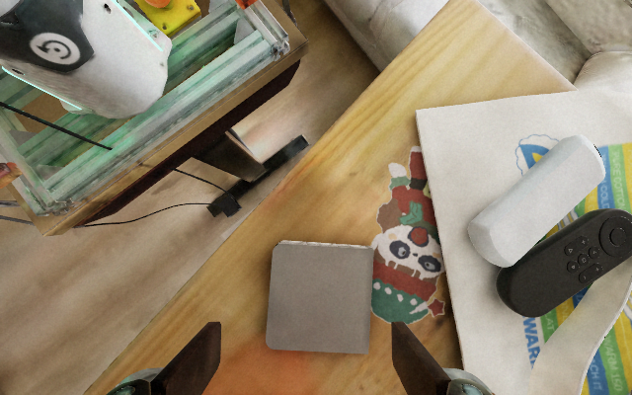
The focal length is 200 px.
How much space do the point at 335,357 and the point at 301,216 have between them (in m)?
0.108

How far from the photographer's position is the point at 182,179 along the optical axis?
3.587 feet

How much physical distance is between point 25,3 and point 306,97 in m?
1.067

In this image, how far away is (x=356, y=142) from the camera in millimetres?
157

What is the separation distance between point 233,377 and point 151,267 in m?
1.251

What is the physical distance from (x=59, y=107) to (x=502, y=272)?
2.220 ft

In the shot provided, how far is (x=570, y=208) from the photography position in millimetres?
137

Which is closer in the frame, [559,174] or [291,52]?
[559,174]

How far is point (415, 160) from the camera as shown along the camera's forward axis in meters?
0.158

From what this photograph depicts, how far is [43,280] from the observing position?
3.420ft

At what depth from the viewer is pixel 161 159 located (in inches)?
15.19

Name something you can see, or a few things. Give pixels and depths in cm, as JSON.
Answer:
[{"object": "small book", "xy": [301, 313], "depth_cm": 13.5}]

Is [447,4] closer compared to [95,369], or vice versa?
[447,4]

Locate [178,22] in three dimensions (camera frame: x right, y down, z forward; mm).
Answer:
(-235, -299, 339)

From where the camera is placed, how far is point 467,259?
0.478 feet

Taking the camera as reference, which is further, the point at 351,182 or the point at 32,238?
the point at 32,238

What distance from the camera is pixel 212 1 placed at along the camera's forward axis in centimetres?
34.8

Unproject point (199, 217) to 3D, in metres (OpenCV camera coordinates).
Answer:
(-0.632, 0.110, 1.084)
